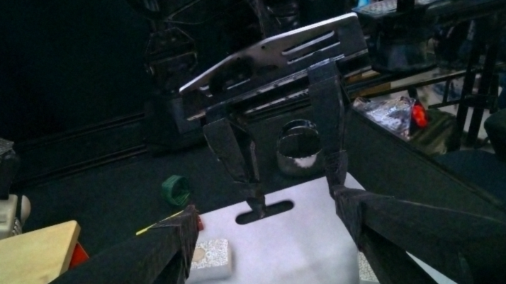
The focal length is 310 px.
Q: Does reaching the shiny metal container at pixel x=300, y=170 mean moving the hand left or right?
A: right
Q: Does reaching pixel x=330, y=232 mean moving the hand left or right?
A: right
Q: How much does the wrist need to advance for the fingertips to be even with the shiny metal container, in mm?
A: 280
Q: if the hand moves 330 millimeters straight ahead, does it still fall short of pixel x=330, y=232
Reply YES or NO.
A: NO
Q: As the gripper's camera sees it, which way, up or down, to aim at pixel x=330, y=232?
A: down
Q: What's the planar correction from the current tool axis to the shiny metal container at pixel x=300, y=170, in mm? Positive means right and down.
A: (81, 140)
